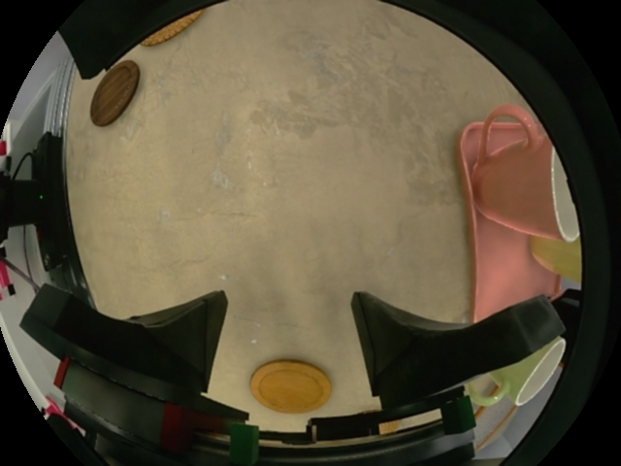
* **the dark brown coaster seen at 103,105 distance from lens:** 155 mm.
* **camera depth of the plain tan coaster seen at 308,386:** 202 mm.
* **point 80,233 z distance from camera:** 182 mm.
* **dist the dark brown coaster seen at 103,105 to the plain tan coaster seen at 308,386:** 409 mm.
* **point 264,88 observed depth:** 168 mm.
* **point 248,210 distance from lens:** 183 mm.
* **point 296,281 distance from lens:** 191 mm.
